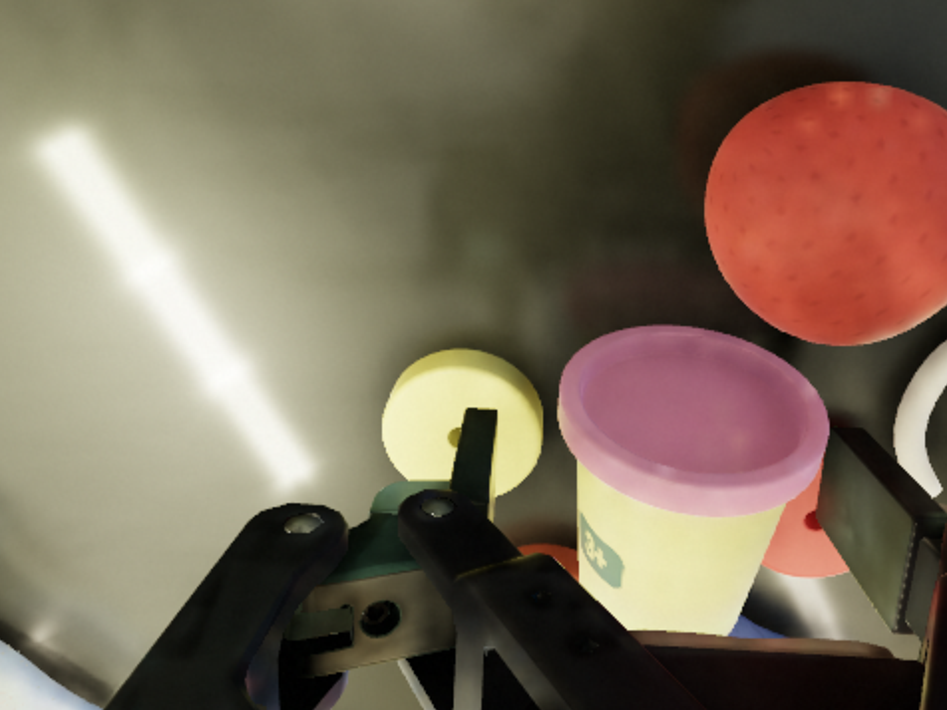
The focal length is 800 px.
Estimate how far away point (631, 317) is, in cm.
17.9
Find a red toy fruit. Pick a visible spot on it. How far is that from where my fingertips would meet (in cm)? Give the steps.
Where the fingertips would meet: pixel (654, 448), depth ≈ 17.1 cm
Red toy fruit: pixel (894, 235), depth ≈ 12.1 cm
Forward = object depth − fingertip depth = 12.1 − 17.1 = -5.0 cm
Right of the fingertips ≈ 2.8 cm
Down from the fingertips ≈ -4.2 cm
Total distance = √(forward² + right² + down²) = √((-5.0)² + 2.8² + (-4.2)²) = 7.1 cm
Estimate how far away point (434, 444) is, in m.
0.184
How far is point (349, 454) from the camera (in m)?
0.200
